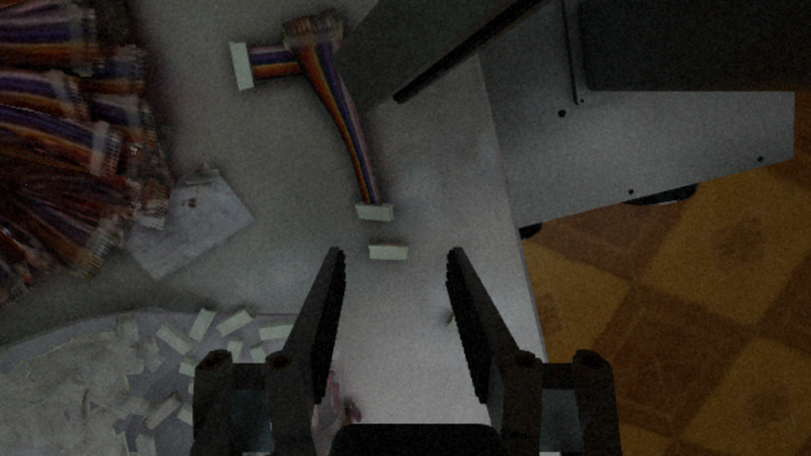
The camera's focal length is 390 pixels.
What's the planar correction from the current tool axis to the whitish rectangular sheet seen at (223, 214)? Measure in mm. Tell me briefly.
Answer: Go 92 millimetres left and 19 millimetres up.
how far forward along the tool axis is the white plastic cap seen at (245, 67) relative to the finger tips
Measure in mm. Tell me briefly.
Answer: Roughly 23 millimetres ahead of the tips.
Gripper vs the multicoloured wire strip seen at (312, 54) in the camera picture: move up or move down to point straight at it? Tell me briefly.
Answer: The answer is up.
